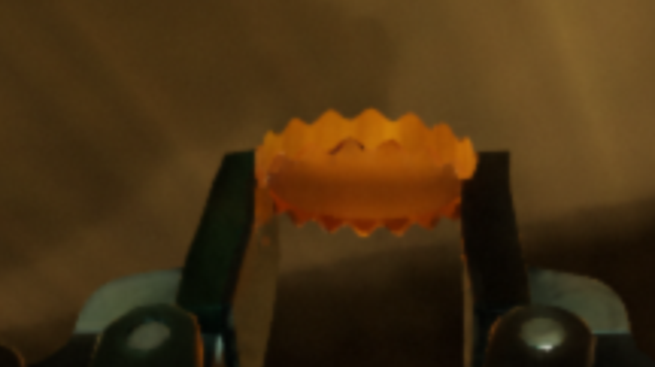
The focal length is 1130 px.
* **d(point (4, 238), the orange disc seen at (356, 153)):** 18.3 cm.
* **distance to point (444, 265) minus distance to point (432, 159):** 16.1 cm.
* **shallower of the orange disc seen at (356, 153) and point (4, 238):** The orange disc seen at (356, 153).
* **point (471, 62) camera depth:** 24.9 cm.
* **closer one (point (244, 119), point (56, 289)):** Point (244, 119).
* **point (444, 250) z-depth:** 30.7 cm.
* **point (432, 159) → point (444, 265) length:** 16.5 cm.
